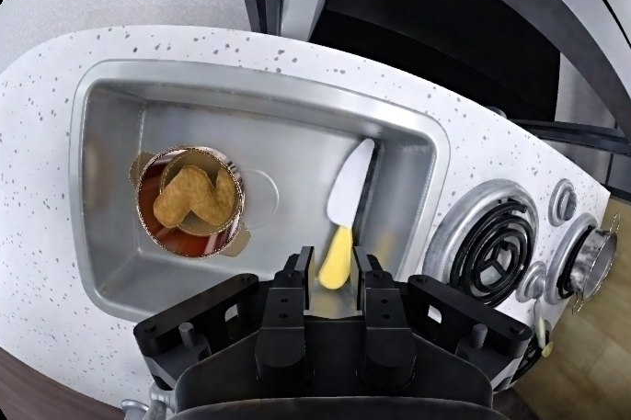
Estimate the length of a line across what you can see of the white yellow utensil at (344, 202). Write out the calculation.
Physical size ≈ 12.7 cm
Edges: (328, 288), (355, 149)
Size in the image = √((355 − 328)² + (288 − 149)²) = 142 px
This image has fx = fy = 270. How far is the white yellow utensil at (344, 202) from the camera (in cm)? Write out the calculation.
Distance = focal length × physical size / size in the image = 270 × 12.7 / 142 = 24.1 cm
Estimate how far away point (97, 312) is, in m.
0.147
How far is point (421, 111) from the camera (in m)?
0.154
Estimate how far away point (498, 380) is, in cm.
5.9
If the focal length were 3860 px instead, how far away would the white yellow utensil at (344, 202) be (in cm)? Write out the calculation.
Distance = focal length × physical size / size in the image = 3860 × 12.7 / 142 = 345.2 cm
